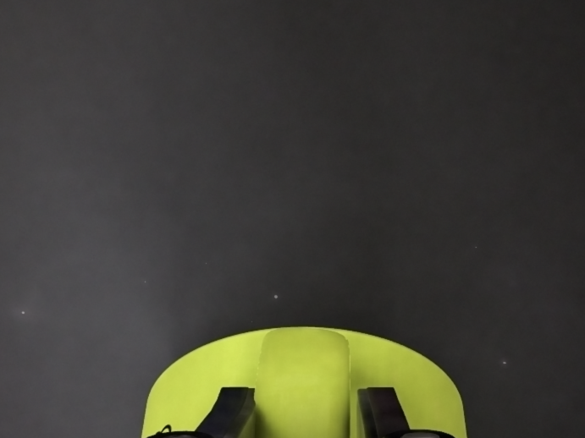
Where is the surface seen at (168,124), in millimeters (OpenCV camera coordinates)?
(-35, -27, 267)

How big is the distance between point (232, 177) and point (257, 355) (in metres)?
0.071

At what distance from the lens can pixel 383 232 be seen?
267mm

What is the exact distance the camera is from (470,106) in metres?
0.261

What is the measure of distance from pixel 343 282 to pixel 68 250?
80 mm

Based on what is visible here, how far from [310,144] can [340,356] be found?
0.105 metres

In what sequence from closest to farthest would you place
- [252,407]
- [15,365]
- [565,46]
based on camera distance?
[252,407]
[565,46]
[15,365]

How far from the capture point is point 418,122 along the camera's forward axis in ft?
0.861

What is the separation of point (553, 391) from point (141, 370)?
0.397 feet

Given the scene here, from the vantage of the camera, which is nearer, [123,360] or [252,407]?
[252,407]

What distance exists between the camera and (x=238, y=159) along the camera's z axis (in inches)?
10.50

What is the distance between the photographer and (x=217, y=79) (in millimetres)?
265

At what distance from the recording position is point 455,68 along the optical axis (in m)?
0.260

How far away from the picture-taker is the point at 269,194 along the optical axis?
0.267 metres

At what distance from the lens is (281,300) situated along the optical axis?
27.1cm

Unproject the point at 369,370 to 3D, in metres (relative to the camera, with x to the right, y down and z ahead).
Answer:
(0.017, 0.034, 0.210)

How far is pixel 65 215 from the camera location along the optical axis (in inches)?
10.70

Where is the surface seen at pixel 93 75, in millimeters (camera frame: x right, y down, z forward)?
(-56, -40, 267)

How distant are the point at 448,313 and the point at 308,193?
0.175 ft

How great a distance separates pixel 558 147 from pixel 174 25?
0.113 m

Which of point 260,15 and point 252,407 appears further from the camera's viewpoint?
point 260,15

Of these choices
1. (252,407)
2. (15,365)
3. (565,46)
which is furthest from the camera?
(15,365)

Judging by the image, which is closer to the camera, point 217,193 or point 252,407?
point 252,407
